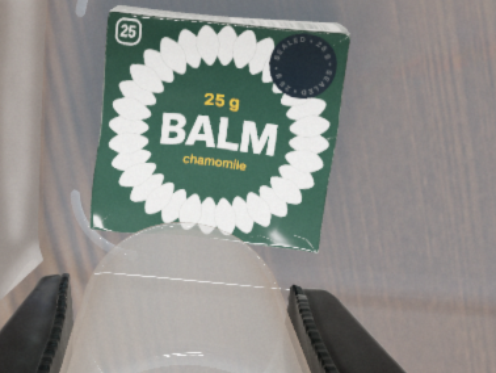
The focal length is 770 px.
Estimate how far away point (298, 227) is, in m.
0.213
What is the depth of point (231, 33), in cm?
20.3
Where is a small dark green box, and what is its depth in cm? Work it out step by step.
Location: (260, 174)
Edges: (101, 114), (336, 139)
Span in pixels = √((336 − 101)² + (139 − 114)²) = 236 px
Physical span ≈ 6.4 cm
Depth = focal length × physical span ÷ span in pixels = 770 × 6.4 ÷ 236 = 20.9 cm
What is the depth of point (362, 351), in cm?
7.9
